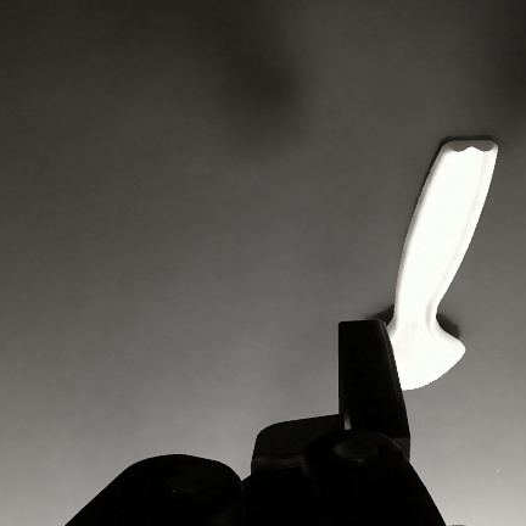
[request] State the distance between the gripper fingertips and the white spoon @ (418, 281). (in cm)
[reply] 8.2
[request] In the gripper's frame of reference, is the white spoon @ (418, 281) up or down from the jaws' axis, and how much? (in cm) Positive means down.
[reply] 1.5
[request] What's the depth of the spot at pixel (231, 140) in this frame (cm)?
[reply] 18.5
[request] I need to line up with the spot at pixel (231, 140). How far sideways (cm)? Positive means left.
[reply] 3.9
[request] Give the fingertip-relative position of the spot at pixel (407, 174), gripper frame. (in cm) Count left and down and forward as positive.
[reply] (0.9, -2.2, 3.9)
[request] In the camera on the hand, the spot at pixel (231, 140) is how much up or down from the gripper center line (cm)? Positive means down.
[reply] -3.1
